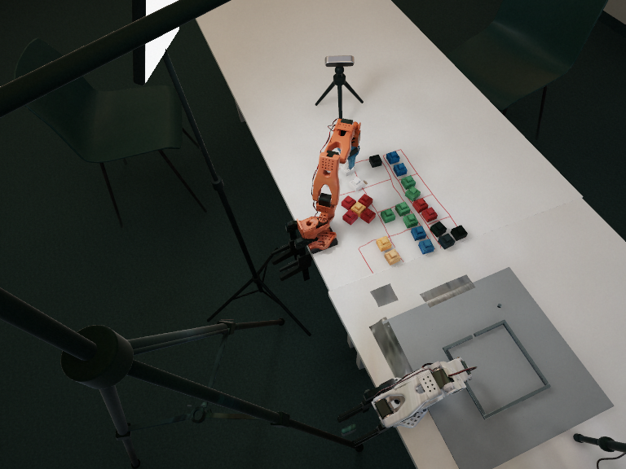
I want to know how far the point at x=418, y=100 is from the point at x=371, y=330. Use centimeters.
approx. 86 cm
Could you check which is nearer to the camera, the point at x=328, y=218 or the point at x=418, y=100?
the point at x=328, y=218
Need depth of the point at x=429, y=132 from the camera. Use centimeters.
approx. 140 cm
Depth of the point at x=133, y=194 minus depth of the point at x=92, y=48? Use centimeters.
approx. 197 cm
